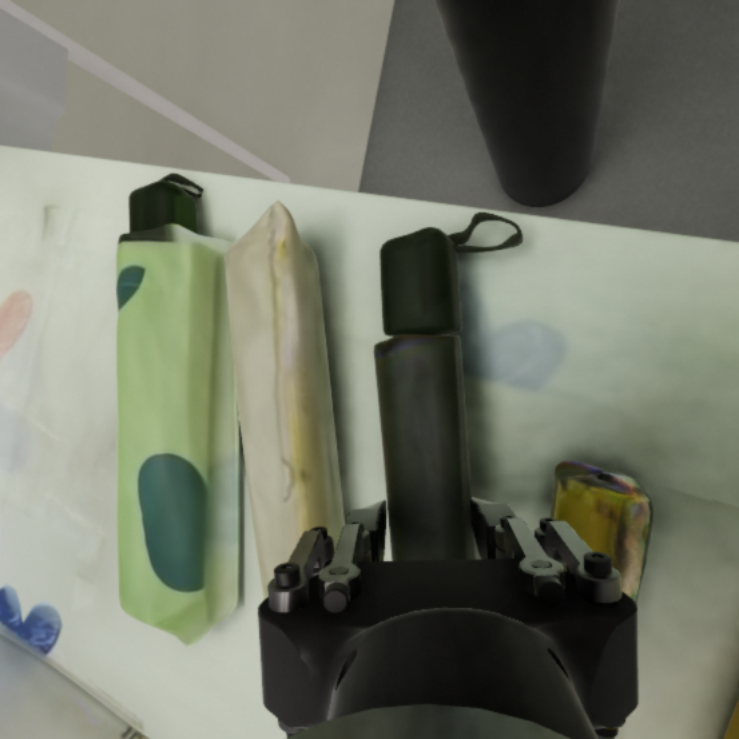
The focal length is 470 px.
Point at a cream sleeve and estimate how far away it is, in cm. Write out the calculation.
Location: (293, 455)
Opposite edges: (237, 403), (331, 394)
Size in pixels = √((331 - 237)² + (403 - 394)²) = 94 px
Physical size ≈ 4.9 cm
Depth = focal length · physical size / size in pixels = 470 · 4.9 / 94 = 24.5 cm
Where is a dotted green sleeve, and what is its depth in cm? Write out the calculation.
Location: (170, 464)
Opposite edges: (177, 224), (177, 638)
Size in pixels = 638 - 224 = 414 px
Physical size ≈ 24.0 cm
Depth = focal length · physical size / size in pixels = 470 · 24.0 / 414 = 27.2 cm
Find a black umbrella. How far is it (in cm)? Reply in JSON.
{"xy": [422, 529], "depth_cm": 20.8}
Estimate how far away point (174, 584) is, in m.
0.276
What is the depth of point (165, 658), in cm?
33.7
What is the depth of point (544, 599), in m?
0.111
